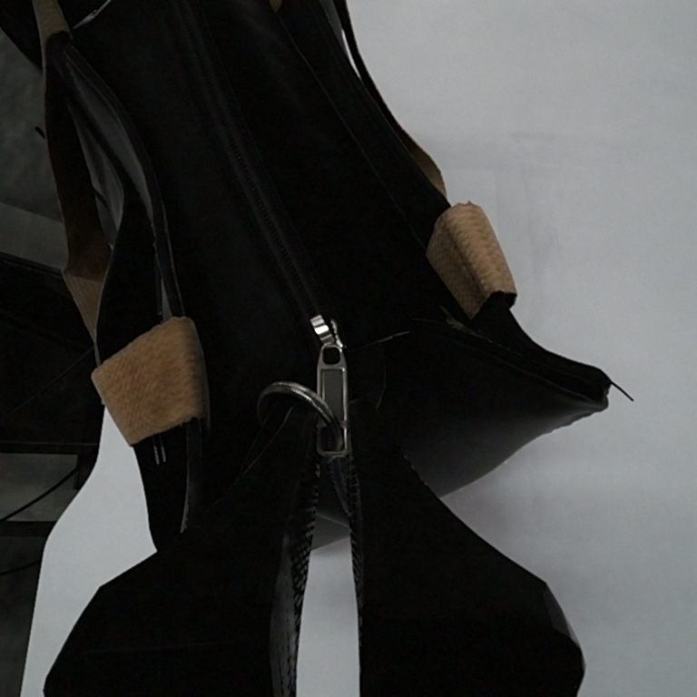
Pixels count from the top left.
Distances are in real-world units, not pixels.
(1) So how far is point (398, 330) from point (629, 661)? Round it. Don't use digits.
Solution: Ten inches
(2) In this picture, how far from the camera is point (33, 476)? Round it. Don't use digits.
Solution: Twenty-eight inches
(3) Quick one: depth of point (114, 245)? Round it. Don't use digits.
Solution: Six inches
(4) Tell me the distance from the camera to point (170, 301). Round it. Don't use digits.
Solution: Five inches
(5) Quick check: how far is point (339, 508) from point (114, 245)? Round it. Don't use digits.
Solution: Five inches
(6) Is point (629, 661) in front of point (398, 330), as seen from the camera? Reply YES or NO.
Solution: NO
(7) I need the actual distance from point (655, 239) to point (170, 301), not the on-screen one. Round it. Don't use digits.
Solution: Thirteen inches
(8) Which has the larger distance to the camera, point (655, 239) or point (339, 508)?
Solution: Point (655, 239)
